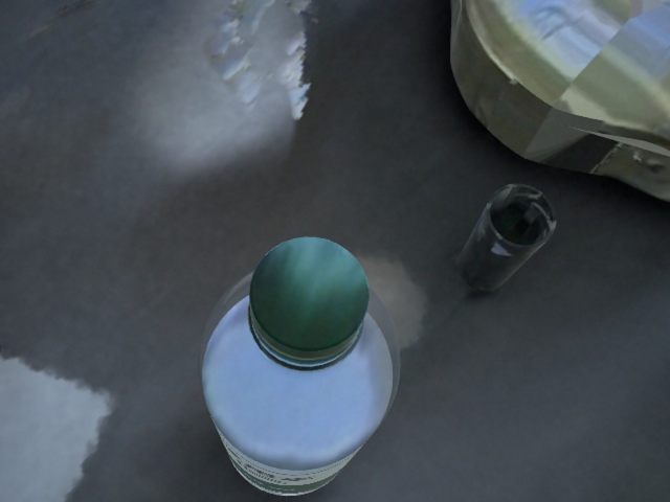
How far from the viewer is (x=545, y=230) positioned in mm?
387

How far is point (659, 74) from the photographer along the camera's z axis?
1.361ft

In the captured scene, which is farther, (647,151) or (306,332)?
(647,151)

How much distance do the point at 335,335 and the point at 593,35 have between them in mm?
300

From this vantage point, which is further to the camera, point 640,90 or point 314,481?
point 640,90

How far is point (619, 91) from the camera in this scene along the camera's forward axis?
410 mm

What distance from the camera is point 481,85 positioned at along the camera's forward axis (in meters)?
0.444

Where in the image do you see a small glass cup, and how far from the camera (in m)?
(507, 227), 0.425 m

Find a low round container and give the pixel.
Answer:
(479,98)

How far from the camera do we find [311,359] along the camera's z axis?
20.1 cm

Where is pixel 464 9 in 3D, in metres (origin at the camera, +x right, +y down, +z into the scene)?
(0.073, -0.136, 0.435)

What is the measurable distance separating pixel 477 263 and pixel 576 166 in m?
0.100

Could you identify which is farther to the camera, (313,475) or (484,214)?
(484,214)

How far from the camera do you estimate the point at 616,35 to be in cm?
42.1

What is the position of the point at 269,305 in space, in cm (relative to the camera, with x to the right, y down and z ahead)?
(-1.7, 1.4, 19.5)

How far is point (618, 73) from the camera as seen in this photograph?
1.356 feet

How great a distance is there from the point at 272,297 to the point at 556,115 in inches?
10.54

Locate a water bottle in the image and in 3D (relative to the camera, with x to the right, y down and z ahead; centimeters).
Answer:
(322, 429), at (-0.4, 5.2, 22.4)

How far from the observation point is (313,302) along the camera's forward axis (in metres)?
0.197

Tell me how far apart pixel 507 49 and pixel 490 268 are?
0.388 ft
